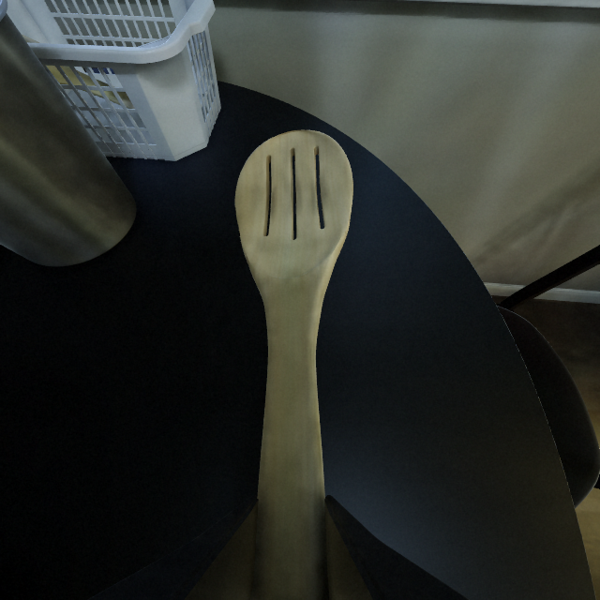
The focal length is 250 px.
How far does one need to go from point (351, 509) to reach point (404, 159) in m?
0.666

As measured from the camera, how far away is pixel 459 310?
9.43 inches

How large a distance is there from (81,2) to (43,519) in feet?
2.244

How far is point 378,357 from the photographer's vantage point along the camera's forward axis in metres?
0.219

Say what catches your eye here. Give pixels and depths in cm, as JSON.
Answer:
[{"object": "wooden spoon", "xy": [292, 532], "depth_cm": 7.0}, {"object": "white plastic basket", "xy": [167, 87], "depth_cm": 26.2}]

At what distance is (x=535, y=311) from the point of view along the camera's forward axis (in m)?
1.066

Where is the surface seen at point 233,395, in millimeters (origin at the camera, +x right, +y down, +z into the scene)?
(-55, 79, 205)

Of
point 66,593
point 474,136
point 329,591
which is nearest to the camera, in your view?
point 329,591

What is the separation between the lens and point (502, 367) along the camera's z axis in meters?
0.217

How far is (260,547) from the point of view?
0.069m

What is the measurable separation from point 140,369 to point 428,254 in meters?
0.303

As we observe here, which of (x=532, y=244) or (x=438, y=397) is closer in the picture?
(x=438, y=397)

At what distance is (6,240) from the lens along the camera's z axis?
0.702 ft

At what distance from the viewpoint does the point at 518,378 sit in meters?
0.213

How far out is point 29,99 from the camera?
0.550ft

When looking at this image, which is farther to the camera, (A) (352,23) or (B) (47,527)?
(A) (352,23)

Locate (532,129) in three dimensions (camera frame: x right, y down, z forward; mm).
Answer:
(475, -348, 505)

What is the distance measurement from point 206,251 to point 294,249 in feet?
0.607
